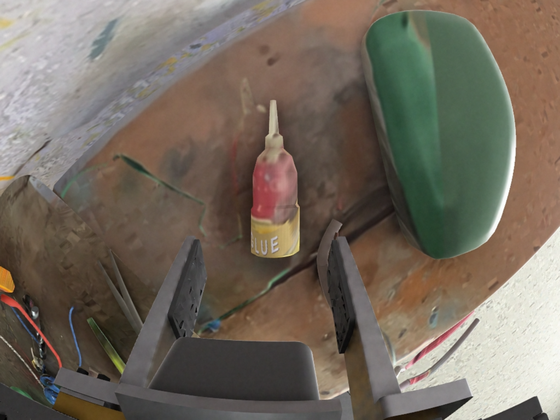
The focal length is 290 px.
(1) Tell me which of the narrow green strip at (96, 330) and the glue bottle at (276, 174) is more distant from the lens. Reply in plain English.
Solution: The narrow green strip sits farther back.
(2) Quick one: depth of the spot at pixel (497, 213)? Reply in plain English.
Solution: Around 15.7 centimetres.
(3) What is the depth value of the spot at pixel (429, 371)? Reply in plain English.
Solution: Looks like 26.2 centimetres.
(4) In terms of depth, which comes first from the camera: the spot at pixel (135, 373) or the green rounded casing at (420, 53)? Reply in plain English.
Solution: Going with the spot at pixel (135, 373).
